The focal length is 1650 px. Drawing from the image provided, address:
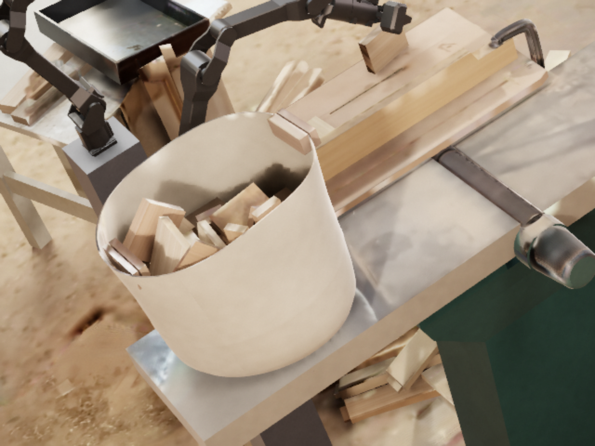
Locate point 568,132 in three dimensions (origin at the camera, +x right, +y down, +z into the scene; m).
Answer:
(0.538, -0.180, 3.281)

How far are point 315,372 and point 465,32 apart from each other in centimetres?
95.4

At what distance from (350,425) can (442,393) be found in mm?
243

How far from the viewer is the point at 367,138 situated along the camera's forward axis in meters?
3.376

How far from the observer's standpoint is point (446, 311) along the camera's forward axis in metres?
3.159

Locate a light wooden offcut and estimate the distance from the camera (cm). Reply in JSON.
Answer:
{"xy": [426, 347], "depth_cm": 397.8}

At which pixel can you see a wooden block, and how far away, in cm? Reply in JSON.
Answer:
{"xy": [382, 48], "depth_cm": 357.5}

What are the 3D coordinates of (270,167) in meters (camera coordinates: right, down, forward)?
(-0.051, -0.103, 3.088)

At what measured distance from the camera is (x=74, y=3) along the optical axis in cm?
419.7

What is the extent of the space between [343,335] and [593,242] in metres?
0.598

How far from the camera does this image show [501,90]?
3.415 m

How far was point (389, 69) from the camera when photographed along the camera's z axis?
3587 millimetres

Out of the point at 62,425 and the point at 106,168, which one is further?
the point at 62,425

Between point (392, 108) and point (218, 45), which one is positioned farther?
point (392, 108)

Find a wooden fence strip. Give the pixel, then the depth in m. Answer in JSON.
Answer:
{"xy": [357, 132], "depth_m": 3.354}

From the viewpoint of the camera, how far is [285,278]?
112.59 inches

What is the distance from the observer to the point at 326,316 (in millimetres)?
2975

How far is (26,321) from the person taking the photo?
15.347ft

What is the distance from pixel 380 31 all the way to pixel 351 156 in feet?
1.110

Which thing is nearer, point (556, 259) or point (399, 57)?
point (556, 259)
